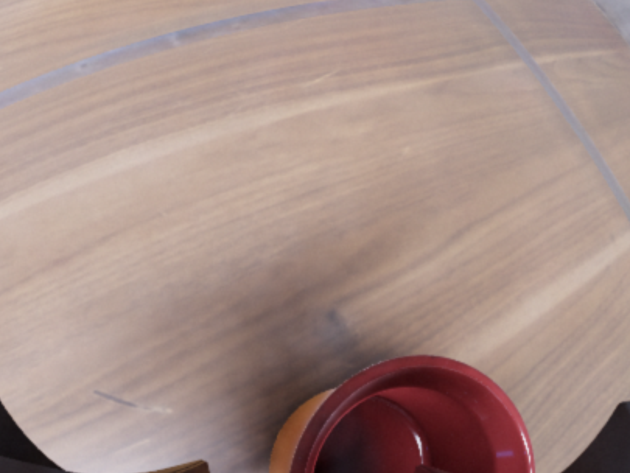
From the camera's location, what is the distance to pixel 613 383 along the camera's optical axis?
0.256 meters

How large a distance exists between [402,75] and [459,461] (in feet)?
0.812

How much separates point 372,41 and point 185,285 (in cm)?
21.8

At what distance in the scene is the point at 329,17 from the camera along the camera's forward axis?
0.316 m

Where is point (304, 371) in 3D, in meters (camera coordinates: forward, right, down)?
(0.218, -0.005, 0.065)

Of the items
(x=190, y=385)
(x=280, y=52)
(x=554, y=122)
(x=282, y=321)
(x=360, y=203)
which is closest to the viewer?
(x=190, y=385)

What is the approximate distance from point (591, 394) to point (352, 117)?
23.5 cm

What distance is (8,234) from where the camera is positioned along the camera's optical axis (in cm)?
20.7

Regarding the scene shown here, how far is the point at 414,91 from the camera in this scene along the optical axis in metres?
0.306

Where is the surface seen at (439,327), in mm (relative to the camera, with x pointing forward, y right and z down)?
(242, 68, 49)

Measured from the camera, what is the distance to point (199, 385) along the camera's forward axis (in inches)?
8.02

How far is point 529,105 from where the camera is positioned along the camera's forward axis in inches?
13.14

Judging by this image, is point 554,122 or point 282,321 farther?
point 554,122

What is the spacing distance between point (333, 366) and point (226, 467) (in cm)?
7.2

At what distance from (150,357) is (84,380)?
0.112ft

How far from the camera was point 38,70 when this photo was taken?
0.247m

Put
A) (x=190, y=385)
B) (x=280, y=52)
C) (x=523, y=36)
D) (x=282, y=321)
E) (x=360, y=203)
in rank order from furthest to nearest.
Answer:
(x=523, y=36) → (x=280, y=52) → (x=360, y=203) → (x=282, y=321) → (x=190, y=385)

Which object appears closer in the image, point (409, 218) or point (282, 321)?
point (282, 321)

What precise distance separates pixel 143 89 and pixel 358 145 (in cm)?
13.4

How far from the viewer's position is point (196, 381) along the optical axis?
0.669 feet

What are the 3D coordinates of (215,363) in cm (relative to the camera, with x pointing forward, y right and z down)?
(20.9, -4.7, 5.9)

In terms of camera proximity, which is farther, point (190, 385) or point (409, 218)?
point (409, 218)

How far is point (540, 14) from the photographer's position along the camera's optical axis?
400 mm
